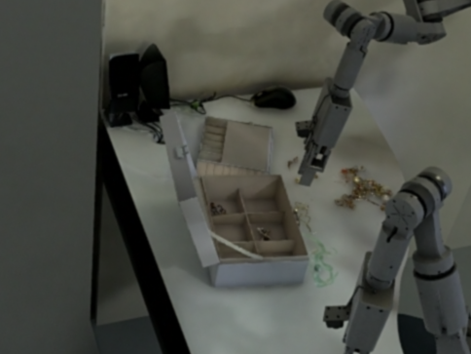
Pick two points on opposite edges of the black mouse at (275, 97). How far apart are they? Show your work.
Actual size ≈ 10.7 cm
Edge pixels: (251, 97), (295, 97)
Apparent size = 295 - 251 = 44 px
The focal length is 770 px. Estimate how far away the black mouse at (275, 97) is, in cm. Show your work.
Depth = focal length * actual size / apparent size = 770 * 10.7 / 44 = 187.2 cm
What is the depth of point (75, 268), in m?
2.321
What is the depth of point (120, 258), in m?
2.030
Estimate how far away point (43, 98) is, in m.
2.944
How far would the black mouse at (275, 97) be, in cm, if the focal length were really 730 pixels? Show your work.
Depth = focal length * actual size / apparent size = 730 * 10.7 / 44 = 177.5 cm
